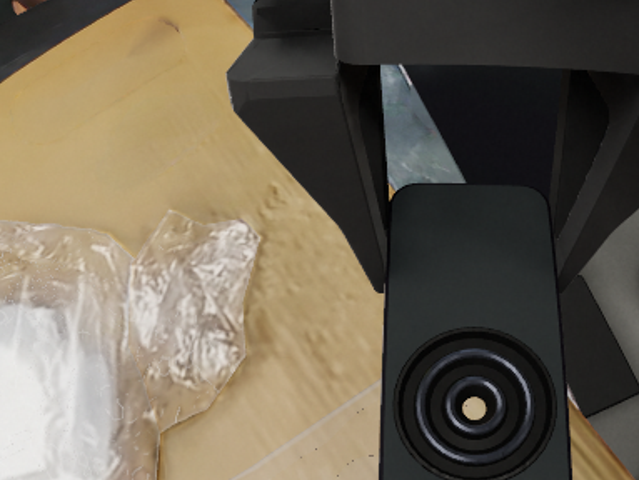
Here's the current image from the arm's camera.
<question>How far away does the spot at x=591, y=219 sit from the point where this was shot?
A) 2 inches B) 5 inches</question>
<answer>B) 5 inches</answer>
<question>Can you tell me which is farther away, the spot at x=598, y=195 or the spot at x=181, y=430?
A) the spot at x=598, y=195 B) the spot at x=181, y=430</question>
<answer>B) the spot at x=181, y=430</answer>
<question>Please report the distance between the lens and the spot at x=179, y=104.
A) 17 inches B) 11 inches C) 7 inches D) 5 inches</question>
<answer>A) 17 inches</answer>
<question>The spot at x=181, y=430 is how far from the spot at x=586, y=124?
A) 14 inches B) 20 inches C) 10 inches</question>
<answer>C) 10 inches</answer>
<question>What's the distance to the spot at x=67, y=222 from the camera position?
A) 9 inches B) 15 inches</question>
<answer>B) 15 inches</answer>
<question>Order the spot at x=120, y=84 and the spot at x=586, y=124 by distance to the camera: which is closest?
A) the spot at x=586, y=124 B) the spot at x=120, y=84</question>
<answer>A) the spot at x=586, y=124</answer>
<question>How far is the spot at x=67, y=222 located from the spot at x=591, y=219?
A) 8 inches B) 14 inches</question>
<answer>B) 14 inches</answer>
